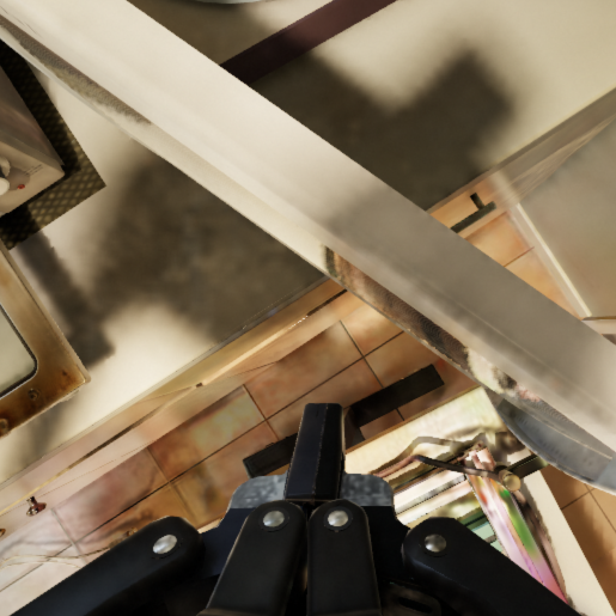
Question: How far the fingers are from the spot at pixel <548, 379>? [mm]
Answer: about 70 mm

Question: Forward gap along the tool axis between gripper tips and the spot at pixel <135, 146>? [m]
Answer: about 0.378 m

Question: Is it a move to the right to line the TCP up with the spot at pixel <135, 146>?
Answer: no

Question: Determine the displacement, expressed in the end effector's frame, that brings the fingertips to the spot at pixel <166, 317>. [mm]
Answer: left by 191 mm; down by 102 mm; forward by 301 mm

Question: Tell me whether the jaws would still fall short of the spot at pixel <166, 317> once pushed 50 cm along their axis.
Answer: no

